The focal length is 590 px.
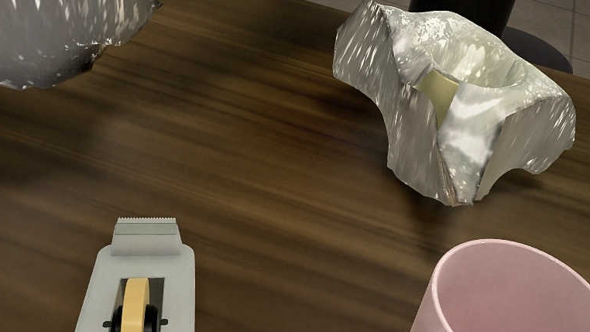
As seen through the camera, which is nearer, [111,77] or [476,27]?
[476,27]

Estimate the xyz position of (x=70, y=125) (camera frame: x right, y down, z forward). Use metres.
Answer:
(-0.170, -0.031, 0.463)

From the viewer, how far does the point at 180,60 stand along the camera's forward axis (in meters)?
0.562

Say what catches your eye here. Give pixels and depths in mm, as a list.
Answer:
- crumpled shiny wrapping [444,143]: 390 mm
- white tape dispenser [114,316]: 277 mm

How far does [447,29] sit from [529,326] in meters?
0.242

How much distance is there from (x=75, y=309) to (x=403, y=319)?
188mm

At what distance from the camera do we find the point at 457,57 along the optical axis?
44.6 cm

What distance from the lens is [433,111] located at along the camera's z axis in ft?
1.318

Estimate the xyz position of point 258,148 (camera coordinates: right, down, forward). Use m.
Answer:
(-0.029, -0.014, 0.471)

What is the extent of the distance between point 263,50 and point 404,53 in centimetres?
20.9

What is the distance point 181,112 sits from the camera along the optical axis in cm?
49.6

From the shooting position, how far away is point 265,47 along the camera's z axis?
1.987 feet

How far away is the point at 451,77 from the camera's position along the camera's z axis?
0.404m

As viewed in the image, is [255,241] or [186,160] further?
[186,160]

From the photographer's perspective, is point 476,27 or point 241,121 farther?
point 241,121

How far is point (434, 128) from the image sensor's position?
1.327 feet

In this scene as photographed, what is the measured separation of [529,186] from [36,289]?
1.205ft

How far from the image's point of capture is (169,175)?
1.420 feet
